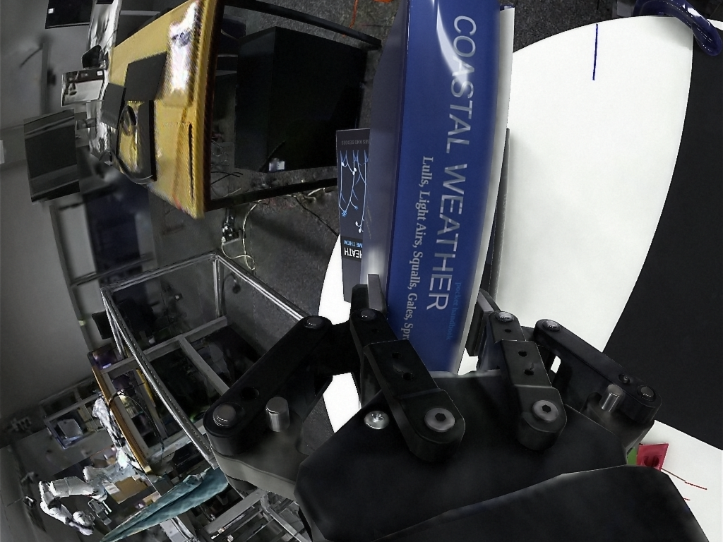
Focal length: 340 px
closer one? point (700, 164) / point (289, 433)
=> point (289, 433)
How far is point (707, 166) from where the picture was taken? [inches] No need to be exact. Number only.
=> 7
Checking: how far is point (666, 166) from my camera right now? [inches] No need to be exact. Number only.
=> 9
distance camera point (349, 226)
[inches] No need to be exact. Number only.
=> 17
